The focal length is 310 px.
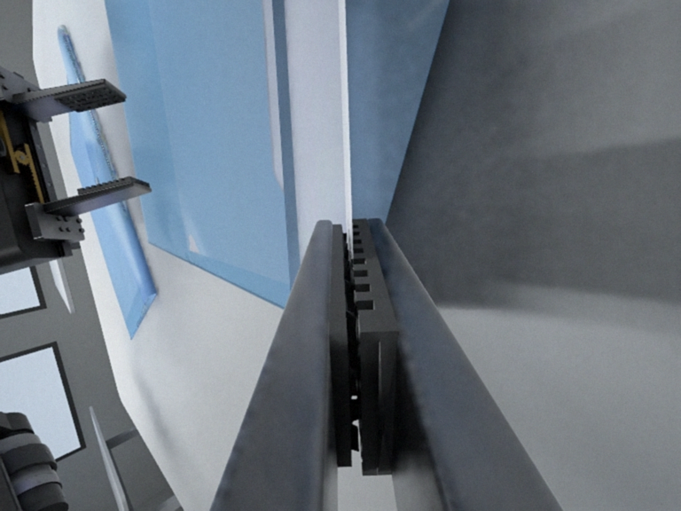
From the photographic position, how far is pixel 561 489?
7.7 cm

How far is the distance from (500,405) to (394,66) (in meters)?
0.090

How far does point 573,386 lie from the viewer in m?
0.071

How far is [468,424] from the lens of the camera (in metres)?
0.023

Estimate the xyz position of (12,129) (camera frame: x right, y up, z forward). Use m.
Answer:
(-0.241, 0.093, 0.230)

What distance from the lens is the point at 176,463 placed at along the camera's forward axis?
424 millimetres

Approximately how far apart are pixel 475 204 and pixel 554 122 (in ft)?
0.073

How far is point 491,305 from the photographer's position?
80 millimetres

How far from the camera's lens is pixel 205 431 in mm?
293

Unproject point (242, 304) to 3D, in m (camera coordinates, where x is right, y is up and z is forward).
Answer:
(-0.057, -0.029, 0.183)

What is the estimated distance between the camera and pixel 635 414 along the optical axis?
6.4 centimetres

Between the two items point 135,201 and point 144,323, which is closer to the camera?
point 135,201

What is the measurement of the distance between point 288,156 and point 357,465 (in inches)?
5.13

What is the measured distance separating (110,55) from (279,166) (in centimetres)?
26.2

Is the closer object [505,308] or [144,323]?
[505,308]

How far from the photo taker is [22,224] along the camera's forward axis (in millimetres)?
219
